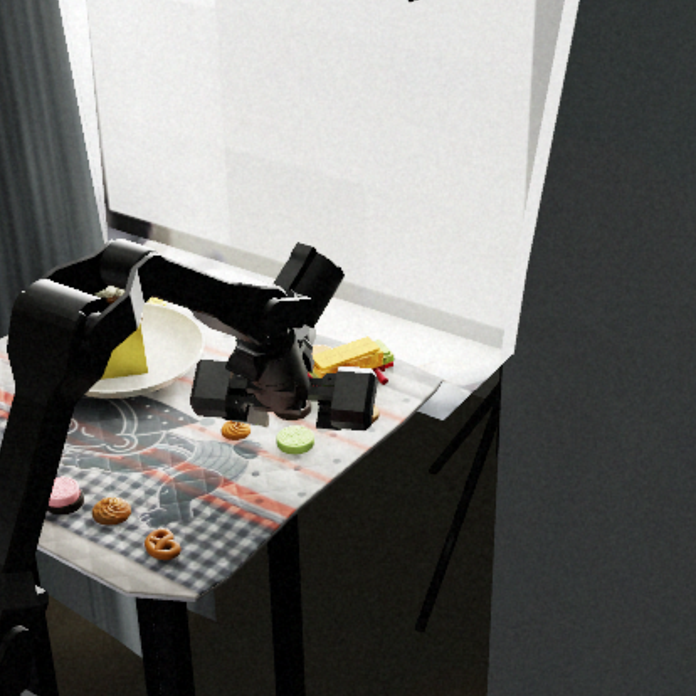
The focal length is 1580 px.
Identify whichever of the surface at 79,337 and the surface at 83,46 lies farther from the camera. It would be the surface at 83,46.
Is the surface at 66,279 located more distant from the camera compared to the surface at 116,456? nope
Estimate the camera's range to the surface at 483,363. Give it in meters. 1.88 meters or so.
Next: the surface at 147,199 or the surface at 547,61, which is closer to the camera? Closer: the surface at 547,61
